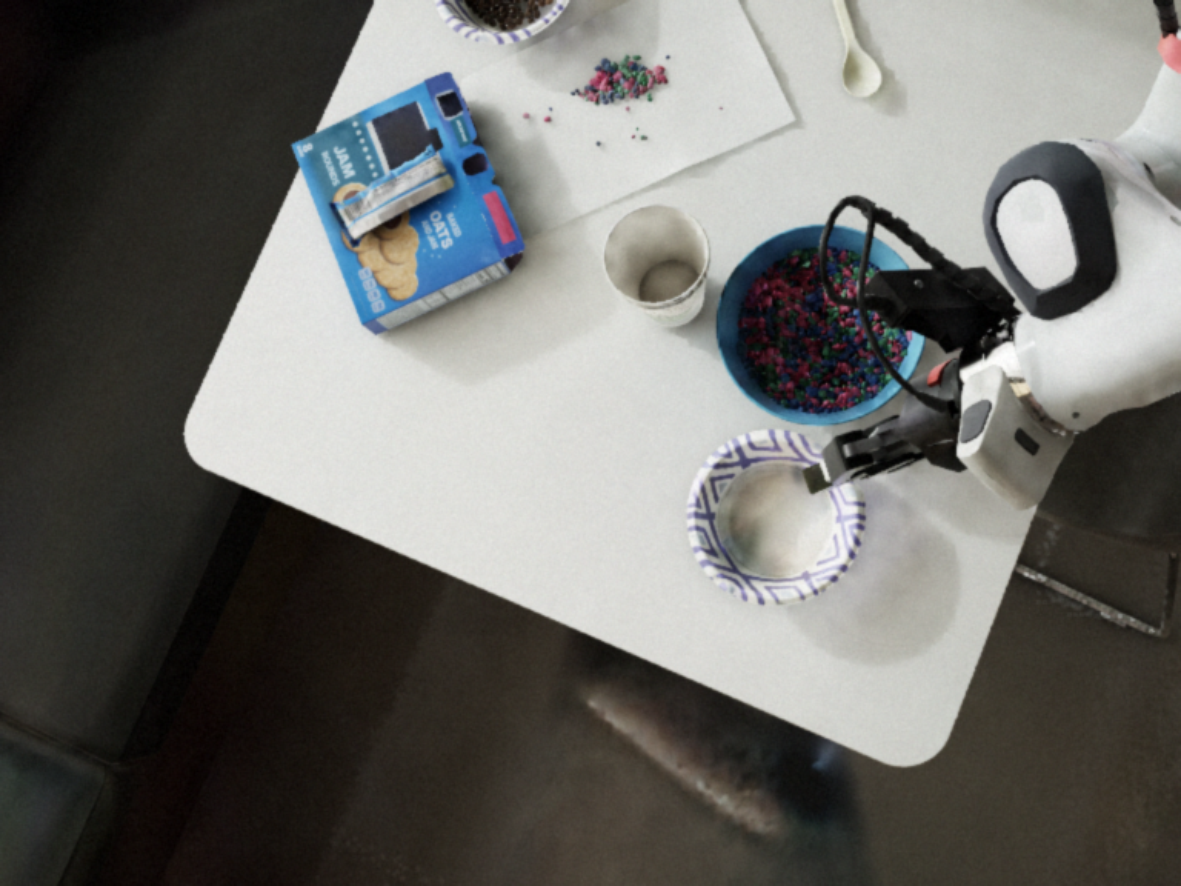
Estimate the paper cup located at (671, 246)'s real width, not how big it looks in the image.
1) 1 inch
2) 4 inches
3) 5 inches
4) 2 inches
2)

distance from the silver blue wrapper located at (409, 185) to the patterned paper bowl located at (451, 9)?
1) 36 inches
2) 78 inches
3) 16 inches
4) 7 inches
4)

